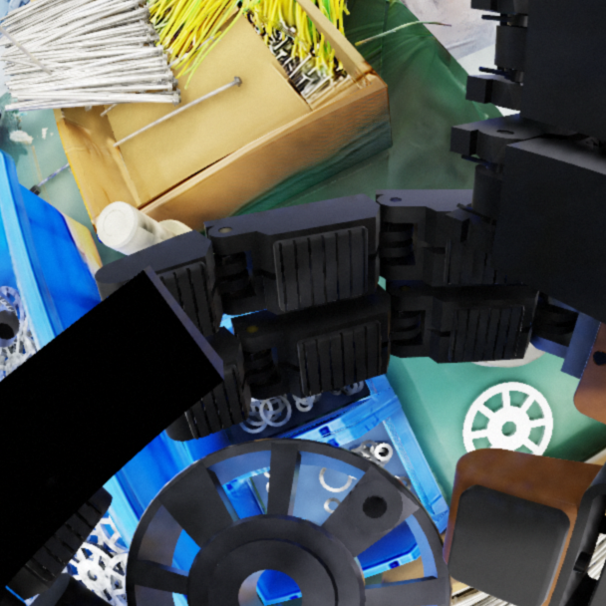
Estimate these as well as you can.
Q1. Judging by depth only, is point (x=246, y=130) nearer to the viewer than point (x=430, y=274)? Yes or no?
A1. no

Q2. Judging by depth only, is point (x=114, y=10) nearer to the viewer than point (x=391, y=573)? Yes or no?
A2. no

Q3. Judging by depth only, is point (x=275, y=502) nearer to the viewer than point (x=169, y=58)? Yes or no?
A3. yes

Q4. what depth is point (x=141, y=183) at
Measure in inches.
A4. 15.5 inches or so.

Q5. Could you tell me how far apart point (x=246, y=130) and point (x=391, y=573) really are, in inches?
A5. Roughly 14.1 inches in a straight line.

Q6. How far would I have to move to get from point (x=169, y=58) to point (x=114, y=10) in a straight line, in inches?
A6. Somewhere around 3.4 inches.

